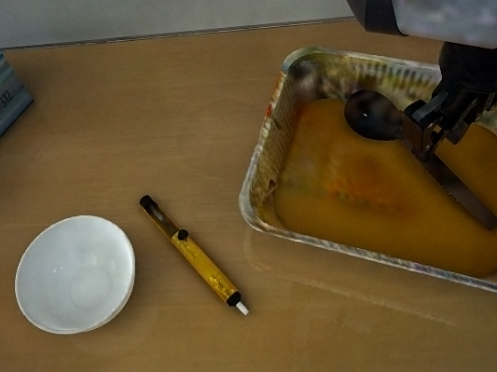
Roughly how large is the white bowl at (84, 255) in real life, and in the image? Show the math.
Actual size ≈ 12.7 cm
Edge pixels: (15, 275), (134, 275)
Size in the image = 134 - 15 = 119 px
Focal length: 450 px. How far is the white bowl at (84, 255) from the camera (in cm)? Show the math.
Depth = focal length × actual size / size in the image = 450 × 12.7 / 119 = 48.0 cm
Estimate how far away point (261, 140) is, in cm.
52.4
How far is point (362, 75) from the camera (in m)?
0.583
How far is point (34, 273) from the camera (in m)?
0.488
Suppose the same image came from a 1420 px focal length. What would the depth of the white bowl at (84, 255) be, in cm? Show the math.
Depth = focal length × actual size / size in the image = 1420 × 12.7 / 119 = 151.5 cm
